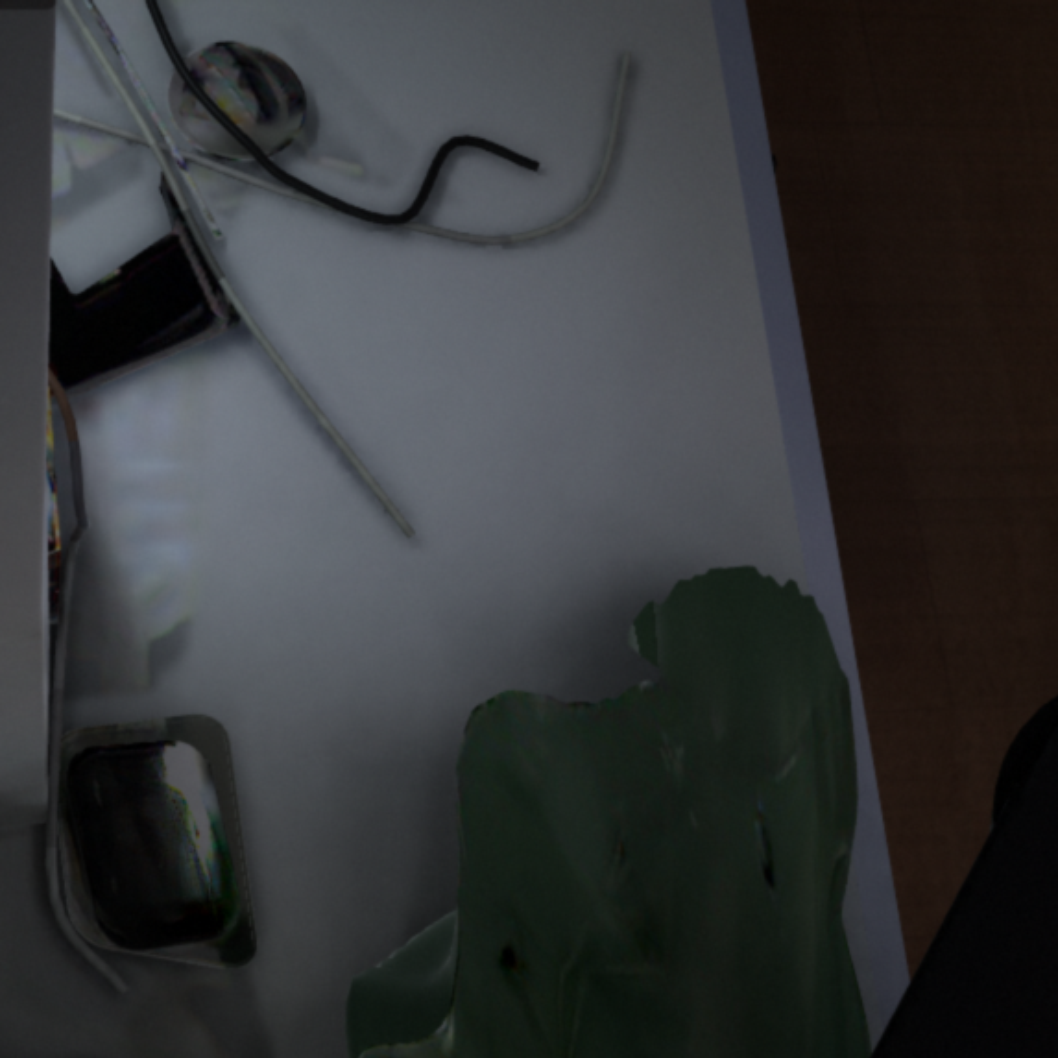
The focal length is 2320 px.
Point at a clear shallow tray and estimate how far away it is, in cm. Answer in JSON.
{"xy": [240, 935], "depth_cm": 106.3}
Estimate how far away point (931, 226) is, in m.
2.22
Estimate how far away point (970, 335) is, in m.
2.19
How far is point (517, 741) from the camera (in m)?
1.00
